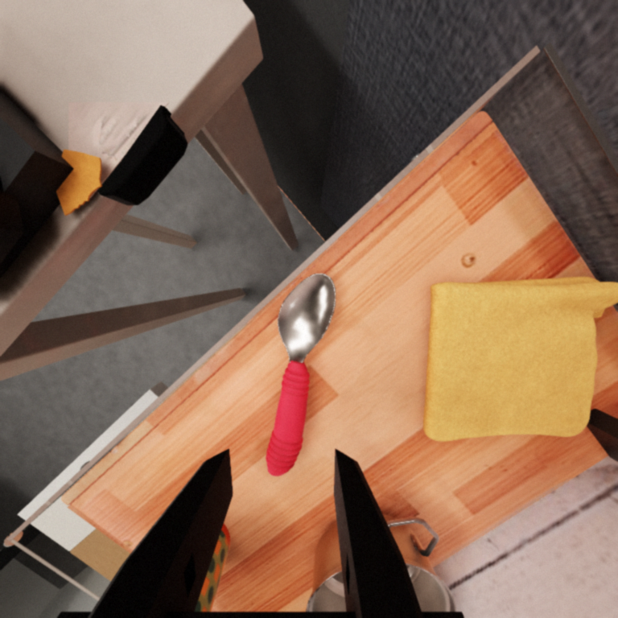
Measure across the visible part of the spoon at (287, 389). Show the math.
True span ≈ 13.8 cm
Edges: (268, 472), (315, 273)
Apparent span = √((315 - 268)² + (472 - 273)²) = 204 px
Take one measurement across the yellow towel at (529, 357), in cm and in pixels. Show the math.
True span ≈ 10.3 cm
Edges: (427, 361), (597, 355)
Apparent span = √((597 - 427)² + (361 - 355)²) = 170 px
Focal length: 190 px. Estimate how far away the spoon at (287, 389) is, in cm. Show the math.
Distance from the camera = focal length × true span / apparent span = 190 × 13.8 / 204 = 12.9 cm
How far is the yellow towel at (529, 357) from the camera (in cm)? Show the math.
Distance from the camera = focal length × true span / apparent span = 190 × 10.3 / 170 = 11.5 cm
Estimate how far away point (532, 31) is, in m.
0.087
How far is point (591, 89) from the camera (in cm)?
8.6
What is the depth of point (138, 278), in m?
0.860
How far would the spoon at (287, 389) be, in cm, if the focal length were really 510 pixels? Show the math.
Distance from the camera = focal length × true span / apparent span = 510 × 13.8 / 204 = 34.5 cm
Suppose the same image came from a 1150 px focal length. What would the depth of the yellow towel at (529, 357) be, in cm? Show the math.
Distance from the camera = focal length × true span / apparent span = 1150 × 10.3 / 170 = 69.7 cm
